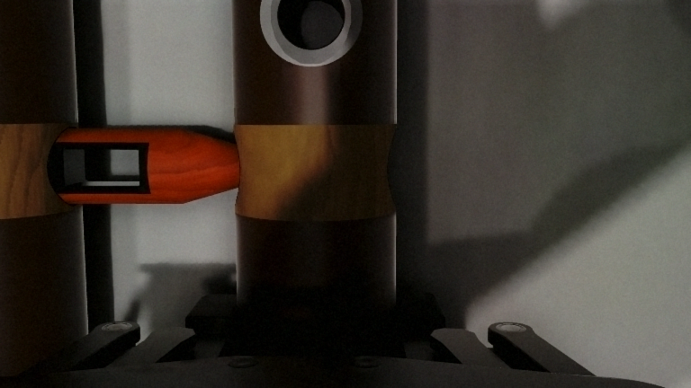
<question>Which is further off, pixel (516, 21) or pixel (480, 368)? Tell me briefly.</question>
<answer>Pixel (516, 21) is further away.</answer>
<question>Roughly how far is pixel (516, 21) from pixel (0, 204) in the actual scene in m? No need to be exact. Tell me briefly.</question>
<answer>That's roughly 0.10 m.</answer>
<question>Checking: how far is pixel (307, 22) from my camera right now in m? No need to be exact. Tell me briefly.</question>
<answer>0.14 m or so.</answer>
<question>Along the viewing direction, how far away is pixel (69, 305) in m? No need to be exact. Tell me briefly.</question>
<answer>Around 0.13 m.</answer>
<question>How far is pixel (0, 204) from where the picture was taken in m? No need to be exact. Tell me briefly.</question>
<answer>It's roughly 0.12 m from the lens.</answer>
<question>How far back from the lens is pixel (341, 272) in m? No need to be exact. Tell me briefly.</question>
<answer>Pixel (341, 272) sits about 0.12 m away.</answer>
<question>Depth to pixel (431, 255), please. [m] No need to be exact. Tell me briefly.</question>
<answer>About 0.15 m.</answer>
